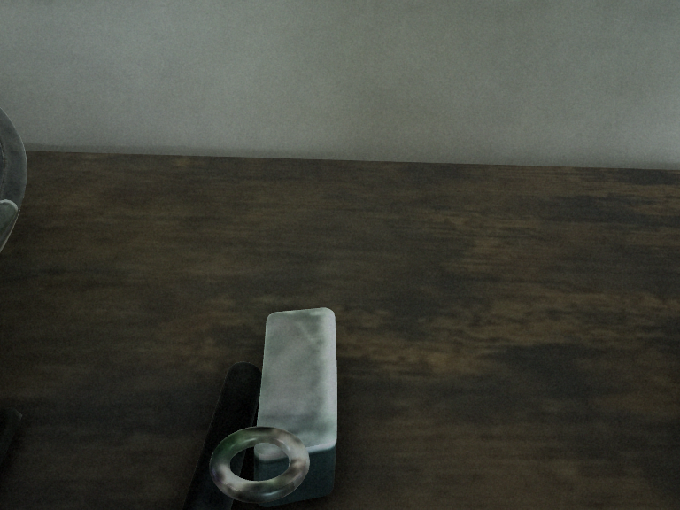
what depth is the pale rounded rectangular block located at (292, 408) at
about 18.9 cm
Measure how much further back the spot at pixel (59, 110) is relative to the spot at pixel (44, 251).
about 8.2 cm
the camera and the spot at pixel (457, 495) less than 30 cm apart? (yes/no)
yes
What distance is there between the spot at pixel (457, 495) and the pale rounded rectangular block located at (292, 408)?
about 4.5 cm
